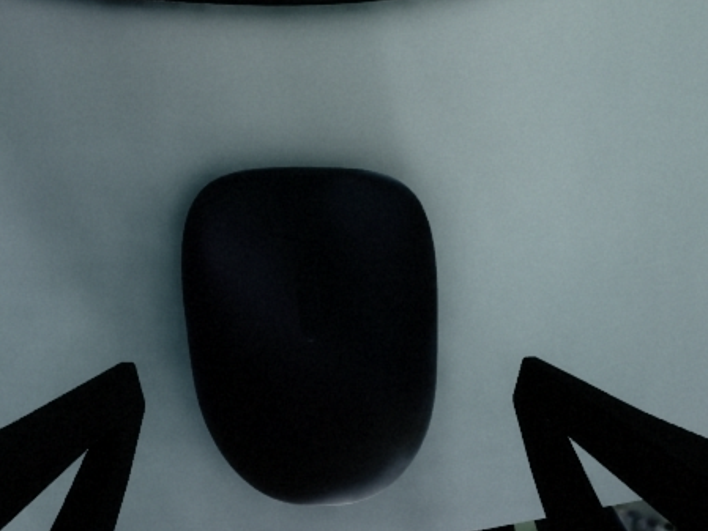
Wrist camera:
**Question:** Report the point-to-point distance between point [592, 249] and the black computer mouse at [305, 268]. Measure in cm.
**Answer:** 8.7 centimeters

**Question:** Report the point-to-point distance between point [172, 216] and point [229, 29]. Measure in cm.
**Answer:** 4.9 centimeters

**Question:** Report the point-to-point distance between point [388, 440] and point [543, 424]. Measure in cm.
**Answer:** 4.1 centimeters

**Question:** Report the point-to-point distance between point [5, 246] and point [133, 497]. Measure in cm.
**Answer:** 9.8 centimeters

